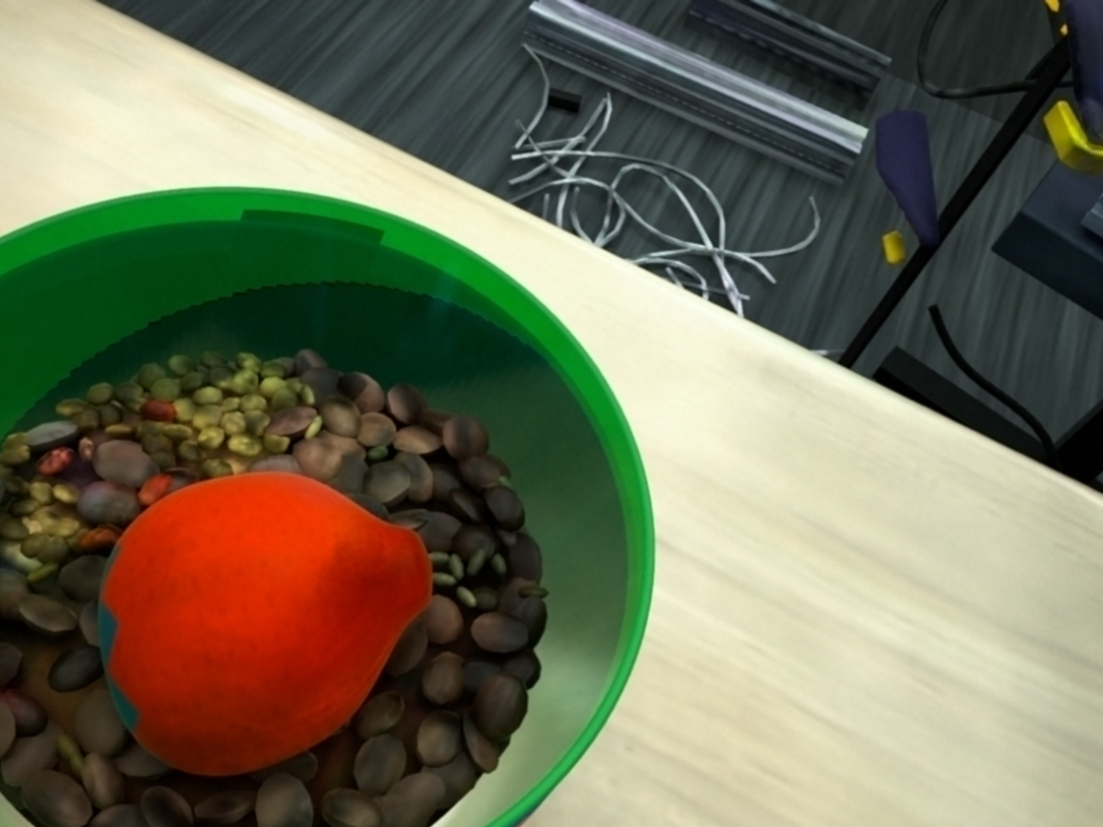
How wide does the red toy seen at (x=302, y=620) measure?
approx. 4.1 centimeters
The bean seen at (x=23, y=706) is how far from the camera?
approx. 15.6 centimeters
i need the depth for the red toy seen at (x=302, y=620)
approx. 14.1 centimeters
